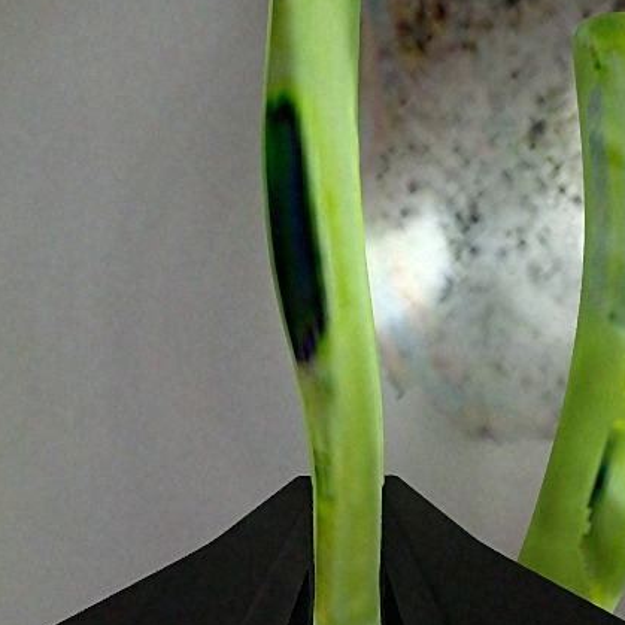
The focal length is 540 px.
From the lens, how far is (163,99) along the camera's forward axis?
3.90 inches

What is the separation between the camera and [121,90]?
0.092m

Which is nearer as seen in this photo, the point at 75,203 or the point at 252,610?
the point at 252,610

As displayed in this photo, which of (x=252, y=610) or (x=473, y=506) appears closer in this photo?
(x=252, y=610)

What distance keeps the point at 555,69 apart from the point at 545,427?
75 mm

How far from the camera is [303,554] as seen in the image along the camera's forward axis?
0.063 metres

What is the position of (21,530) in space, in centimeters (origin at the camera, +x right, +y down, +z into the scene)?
(-4.1, 3.2, 7.9)

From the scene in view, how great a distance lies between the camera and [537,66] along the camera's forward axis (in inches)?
4.30

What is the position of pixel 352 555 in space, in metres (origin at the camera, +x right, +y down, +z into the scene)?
(0.006, 0.036, 0.076)

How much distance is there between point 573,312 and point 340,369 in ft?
0.235

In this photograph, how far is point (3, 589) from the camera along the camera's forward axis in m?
0.071

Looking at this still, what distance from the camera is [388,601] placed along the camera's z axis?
0.227ft

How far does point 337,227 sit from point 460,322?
0.059 metres

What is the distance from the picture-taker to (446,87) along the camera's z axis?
0.372ft

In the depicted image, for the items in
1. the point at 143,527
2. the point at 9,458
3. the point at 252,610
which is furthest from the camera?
the point at 143,527

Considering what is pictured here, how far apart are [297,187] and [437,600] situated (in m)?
0.047

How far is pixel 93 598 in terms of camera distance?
84 millimetres

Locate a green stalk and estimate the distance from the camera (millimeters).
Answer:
(309, 231), 66 millimeters
